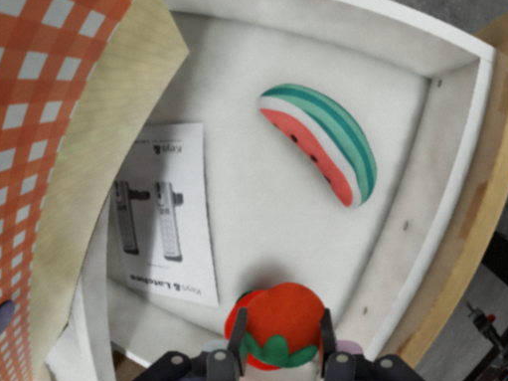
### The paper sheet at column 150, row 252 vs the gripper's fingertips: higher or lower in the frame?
Higher.

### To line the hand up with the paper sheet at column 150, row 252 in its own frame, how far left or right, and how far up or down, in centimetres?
16.9 centimetres left, 3.4 centimetres down.

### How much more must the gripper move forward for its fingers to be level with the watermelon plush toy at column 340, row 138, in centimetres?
Approximately 7.2 centimetres.

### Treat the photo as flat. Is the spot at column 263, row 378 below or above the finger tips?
Below.

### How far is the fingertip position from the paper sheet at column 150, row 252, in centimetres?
Approximately 22.6 centimetres.

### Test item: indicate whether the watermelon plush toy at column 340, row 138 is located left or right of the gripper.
Right.

